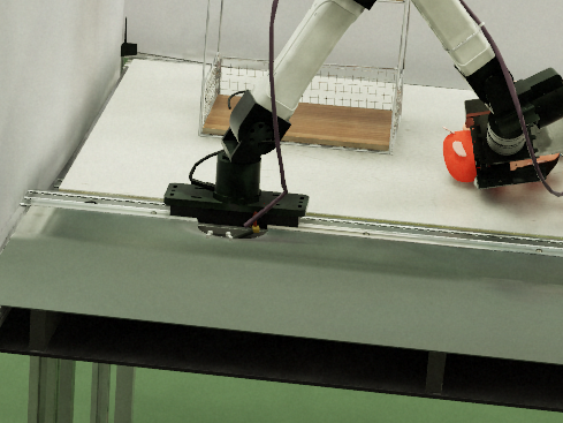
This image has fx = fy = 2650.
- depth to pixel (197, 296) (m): 3.46
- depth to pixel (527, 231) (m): 3.80
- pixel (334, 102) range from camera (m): 4.29
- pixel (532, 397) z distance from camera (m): 3.37
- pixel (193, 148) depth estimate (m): 4.07
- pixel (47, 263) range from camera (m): 3.54
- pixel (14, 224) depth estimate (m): 3.69
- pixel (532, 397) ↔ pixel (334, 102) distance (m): 1.03
